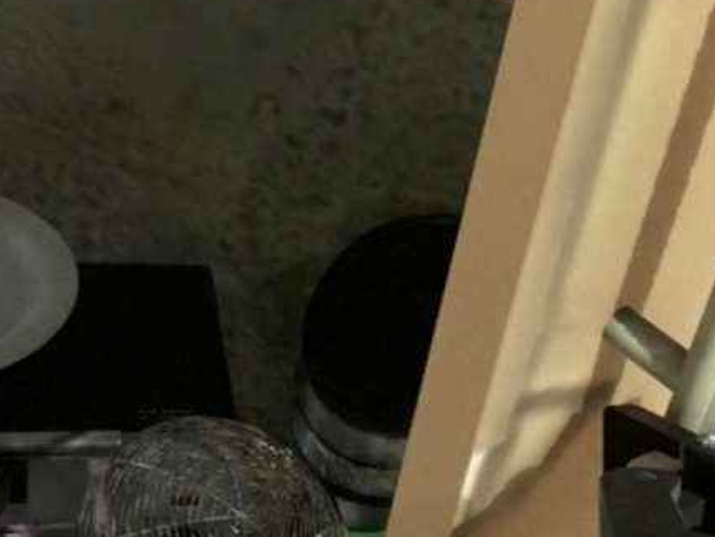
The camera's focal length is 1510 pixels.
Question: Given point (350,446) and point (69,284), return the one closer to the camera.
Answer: point (350,446)

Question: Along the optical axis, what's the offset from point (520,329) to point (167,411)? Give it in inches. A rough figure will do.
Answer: 27

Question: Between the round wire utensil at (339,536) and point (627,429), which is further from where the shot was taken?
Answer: round wire utensil at (339,536)

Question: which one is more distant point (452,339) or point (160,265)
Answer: point (160,265)

